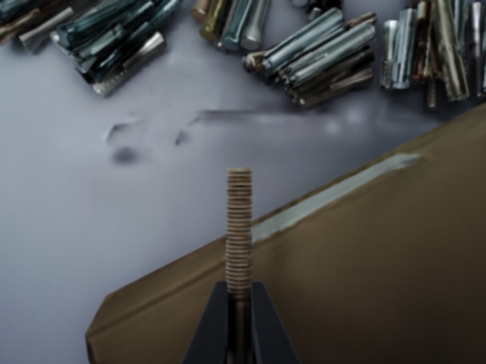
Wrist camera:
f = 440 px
Q: In image terms, is the metal cylinder @ <315, 29> left of the end effector? Write 1 for yes and 0 for no.
A: 0
Q: How far past the fingertips, in the pointing direction, is the metal cylinder @ <315, 29>?
A: About 14.0 centimetres.
